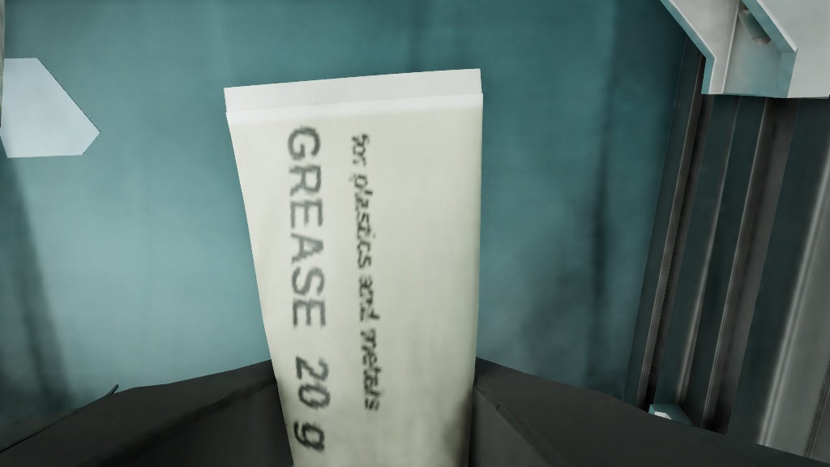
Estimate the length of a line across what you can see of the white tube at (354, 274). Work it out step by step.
Actual size: about 2.7 cm
Endpoints: (256, 282), (479, 266)
Size in the image = sqrt((479 - 256)^2 + (282 - 266)^2) = 224 px
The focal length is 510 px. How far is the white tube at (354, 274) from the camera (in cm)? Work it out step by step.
Depth = focal length * actual size / size in the image = 510 * 2.7 / 224 = 6.1 cm
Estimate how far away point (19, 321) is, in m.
0.107
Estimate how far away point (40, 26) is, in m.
0.090
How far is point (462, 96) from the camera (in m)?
0.060
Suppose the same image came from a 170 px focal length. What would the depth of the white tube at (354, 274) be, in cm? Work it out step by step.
Depth = focal length * actual size / size in the image = 170 * 2.7 / 224 = 2.0 cm
